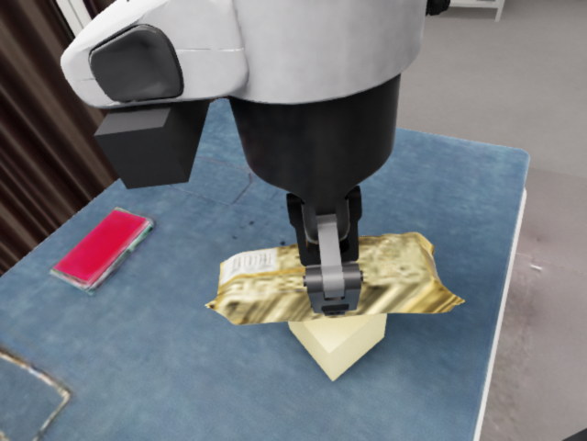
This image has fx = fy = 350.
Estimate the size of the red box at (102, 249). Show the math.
Actual size ≈ 12.2 cm
Opposite edges: (69, 283), (137, 216)
Apparent size = √((137 - 69)² + (283 - 216)²) = 95 px
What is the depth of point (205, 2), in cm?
9.9
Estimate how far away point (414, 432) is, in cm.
30.4
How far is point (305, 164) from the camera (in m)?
0.14
